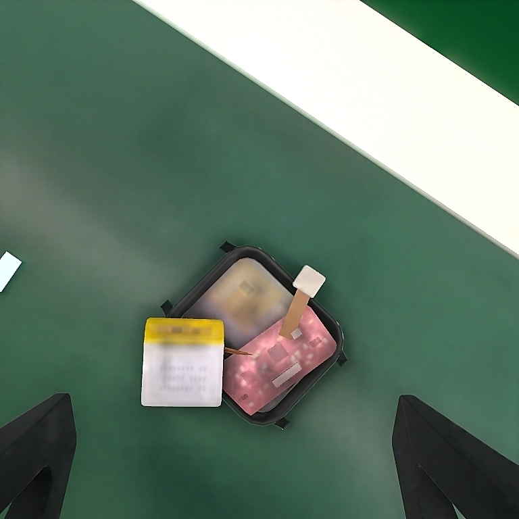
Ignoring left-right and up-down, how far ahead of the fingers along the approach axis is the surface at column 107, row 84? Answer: About 77mm.
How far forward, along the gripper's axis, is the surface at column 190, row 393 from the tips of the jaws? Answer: About 17mm.
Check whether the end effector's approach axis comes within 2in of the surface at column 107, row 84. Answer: Nope.
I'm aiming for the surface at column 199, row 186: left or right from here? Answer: Left.
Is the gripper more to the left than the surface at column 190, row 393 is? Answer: Nope.
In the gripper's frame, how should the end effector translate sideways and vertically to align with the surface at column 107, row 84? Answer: Left: 39mm / up: 61mm.
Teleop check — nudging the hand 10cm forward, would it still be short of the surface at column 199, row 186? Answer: Nope.
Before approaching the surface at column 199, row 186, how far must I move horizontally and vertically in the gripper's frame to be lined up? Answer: Left: 11mm / up: 33mm.
